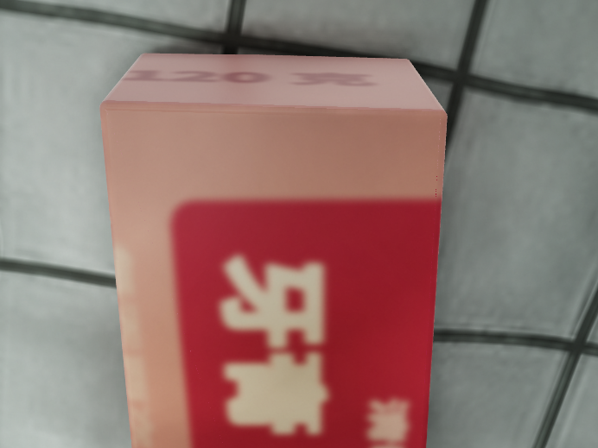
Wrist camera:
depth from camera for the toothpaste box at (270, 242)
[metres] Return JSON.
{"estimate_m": 0.107}
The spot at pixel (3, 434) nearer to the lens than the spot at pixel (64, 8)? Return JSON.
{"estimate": false}
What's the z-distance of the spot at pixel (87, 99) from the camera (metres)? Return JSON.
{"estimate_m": 0.131}
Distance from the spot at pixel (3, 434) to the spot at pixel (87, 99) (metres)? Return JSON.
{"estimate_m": 0.076}
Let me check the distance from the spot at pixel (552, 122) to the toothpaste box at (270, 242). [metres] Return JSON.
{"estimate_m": 0.057}
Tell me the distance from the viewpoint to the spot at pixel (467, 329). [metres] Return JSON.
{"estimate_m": 0.150}
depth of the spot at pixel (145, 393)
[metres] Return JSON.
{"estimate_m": 0.117}
